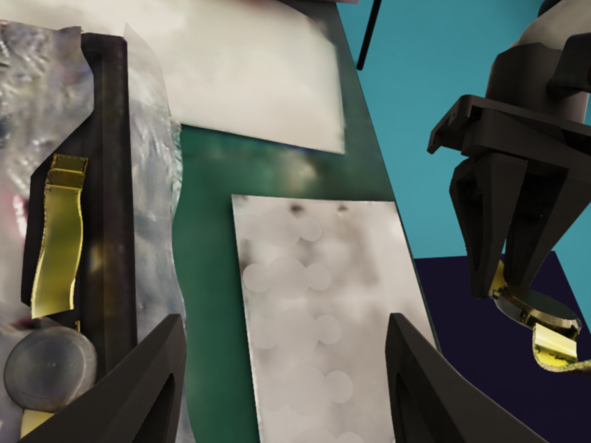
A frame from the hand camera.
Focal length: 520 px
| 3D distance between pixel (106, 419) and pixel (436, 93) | 183 centimetres |
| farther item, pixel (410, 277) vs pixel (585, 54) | pixel (410, 277) |
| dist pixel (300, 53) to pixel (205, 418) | 38 centimetres |
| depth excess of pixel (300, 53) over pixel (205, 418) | 20 centimetres |
